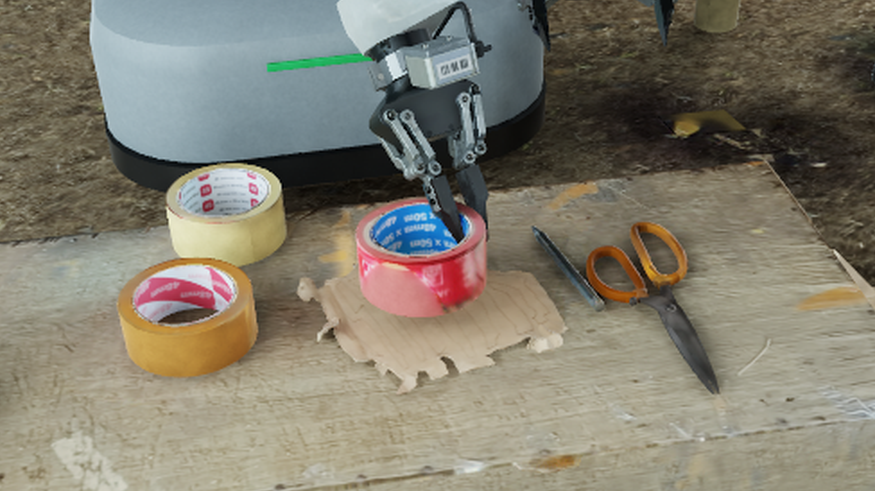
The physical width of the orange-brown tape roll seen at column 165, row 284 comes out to ten centimetres.
